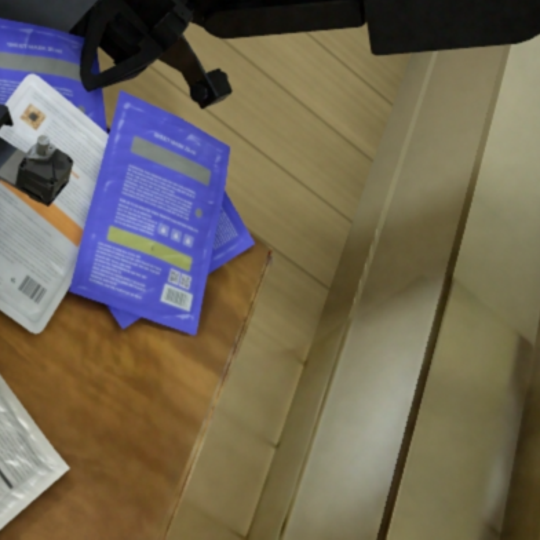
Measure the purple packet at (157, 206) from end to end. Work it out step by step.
Real size ≈ 16.8 cm
Endpoints: (131, 314), (180, 118)
Apparent size = sqrt((180 - 131)^2 + (314 - 118)^2) = 202 px
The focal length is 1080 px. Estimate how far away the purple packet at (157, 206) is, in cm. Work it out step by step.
Distance = focal length * real size / apparent size = 1080 * 16.8 / 202 = 89.8 cm
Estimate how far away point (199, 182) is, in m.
0.892
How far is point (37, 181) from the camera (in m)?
0.649
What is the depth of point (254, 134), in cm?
206.8
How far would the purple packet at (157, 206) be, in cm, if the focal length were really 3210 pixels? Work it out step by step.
Distance = focal length * real size / apparent size = 3210 * 16.8 / 202 = 267.0 cm
